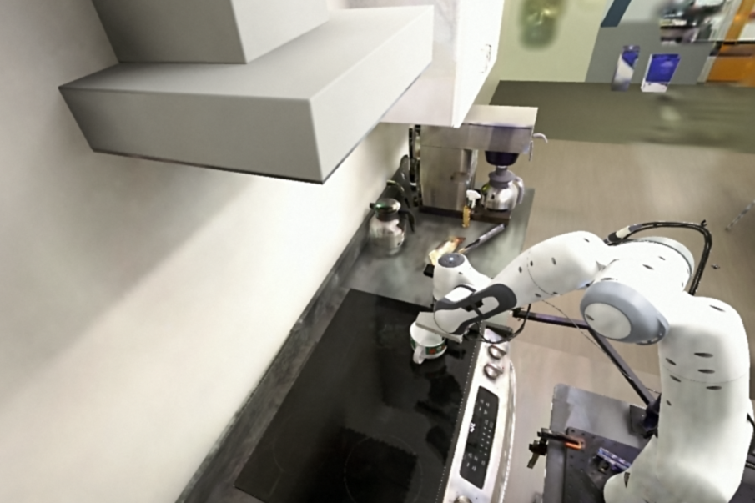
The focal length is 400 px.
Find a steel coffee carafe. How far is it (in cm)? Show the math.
Pixel: (394, 231)
Opposite edges: (392, 198), (392, 248)
Span in pixels = 248 - 198 = 50 px
True span ≈ 21.8 cm
Distance from the camera = focal length × true span / span in pixels = 400 × 21.8 / 50 = 174.4 cm
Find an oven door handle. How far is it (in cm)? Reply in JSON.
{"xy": [513, 388], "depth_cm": 135.7}
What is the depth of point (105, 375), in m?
0.732
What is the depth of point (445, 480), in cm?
103.2
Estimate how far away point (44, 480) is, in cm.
66.4
